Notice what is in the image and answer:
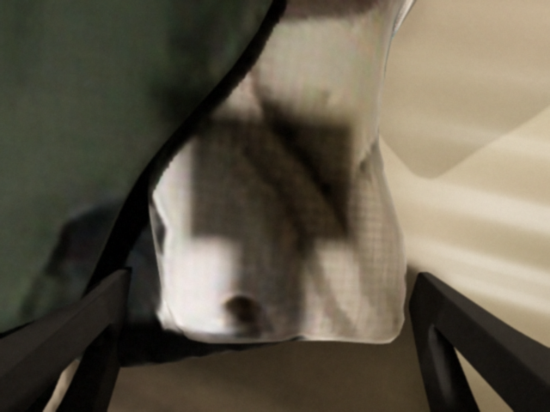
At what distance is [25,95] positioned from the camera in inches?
2.57

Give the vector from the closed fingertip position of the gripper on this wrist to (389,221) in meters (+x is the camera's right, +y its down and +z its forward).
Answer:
(0.035, -0.019, 0.001)

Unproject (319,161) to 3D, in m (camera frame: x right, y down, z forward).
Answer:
(0.011, -0.011, 0.099)

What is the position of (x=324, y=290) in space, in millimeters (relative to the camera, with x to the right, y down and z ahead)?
(13, 22, 100)

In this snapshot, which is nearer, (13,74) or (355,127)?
(13,74)

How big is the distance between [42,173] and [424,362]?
100 millimetres

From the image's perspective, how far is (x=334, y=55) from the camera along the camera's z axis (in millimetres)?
96

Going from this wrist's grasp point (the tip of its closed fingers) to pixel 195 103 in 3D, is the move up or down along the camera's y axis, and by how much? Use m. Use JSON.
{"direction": "up", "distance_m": 0.044}

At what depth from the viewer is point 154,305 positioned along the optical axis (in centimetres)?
10.9

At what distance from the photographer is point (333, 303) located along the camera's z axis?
102mm

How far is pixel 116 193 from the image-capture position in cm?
8.1

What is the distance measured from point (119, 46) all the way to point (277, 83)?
0.039 meters

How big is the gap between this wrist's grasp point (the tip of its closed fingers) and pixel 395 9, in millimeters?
90

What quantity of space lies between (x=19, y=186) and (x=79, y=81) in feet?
0.071

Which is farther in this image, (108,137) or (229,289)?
(229,289)

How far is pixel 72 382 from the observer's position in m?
0.096

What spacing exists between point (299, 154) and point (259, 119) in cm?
1.3

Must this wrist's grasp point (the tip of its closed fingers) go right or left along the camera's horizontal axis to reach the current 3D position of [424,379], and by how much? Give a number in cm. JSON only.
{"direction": "right", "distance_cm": 4.0}

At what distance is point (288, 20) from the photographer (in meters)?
0.091

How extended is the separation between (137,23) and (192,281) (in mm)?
57

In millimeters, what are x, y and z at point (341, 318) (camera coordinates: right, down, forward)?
(18, 30, 105)

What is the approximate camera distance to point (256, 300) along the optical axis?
0.313ft

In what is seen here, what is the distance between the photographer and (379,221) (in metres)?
0.110

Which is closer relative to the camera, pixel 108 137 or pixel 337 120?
pixel 108 137
